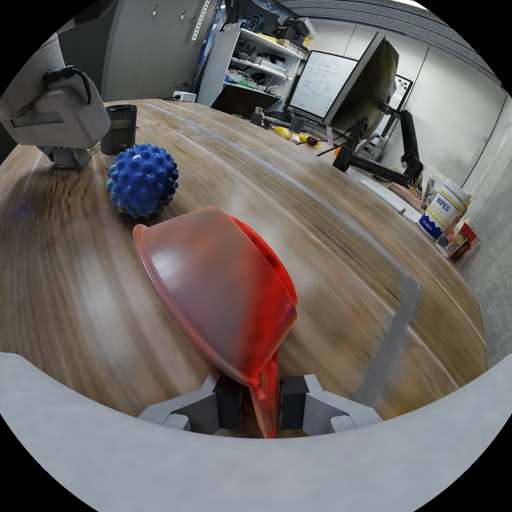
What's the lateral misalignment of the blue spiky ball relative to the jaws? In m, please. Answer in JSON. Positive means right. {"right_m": -0.084}
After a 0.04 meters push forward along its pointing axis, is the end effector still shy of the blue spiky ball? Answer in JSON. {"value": false}
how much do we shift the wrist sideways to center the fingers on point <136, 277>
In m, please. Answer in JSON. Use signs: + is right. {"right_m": -0.082}
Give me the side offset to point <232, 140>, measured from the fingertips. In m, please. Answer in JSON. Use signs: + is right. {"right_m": -0.067}
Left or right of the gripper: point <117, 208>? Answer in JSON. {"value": "left"}
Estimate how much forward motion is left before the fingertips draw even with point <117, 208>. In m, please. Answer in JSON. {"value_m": 0.063}
